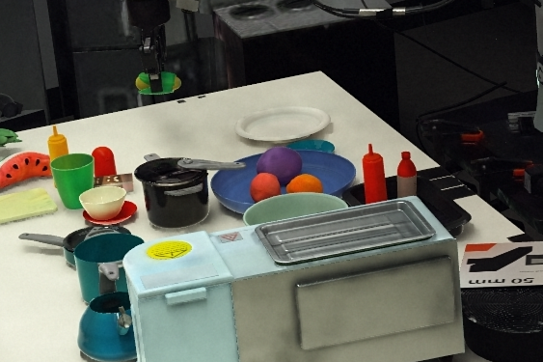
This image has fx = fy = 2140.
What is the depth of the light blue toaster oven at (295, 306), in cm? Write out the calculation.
True size ≈ 45.6 cm
Edges: (134, 336), (459, 276)
Size in pixels = √((459 − 134)² + (336 − 276)²) = 330 px
Distance from the camera = focal length × true size / size in pixels = 2140 × 45.6 / 330 = 295.7 cm
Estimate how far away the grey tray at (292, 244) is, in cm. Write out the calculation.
True size ≈ 23.0 cm
Edges: (264, 245), (424, 217)
Size in pixels = √((424 − 264)² + (245 − 217)²) = 162 px
Distance from the camera = focal length × true size / size in pixels = 2140 × 23.0 / 162 = 303.8 cm
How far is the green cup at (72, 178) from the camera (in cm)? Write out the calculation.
True size ≈ 10.2 cm
Edges: (72, 153), (72, 209)
Size in pixels = 209 − 153 = 56 px
Distance from the camera = focal length × true size / size in pixels = 2140 × 10.2 / 56 = 389.8 cm
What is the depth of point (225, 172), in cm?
373.7
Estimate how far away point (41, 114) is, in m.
4.62
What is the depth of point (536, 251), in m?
3.21
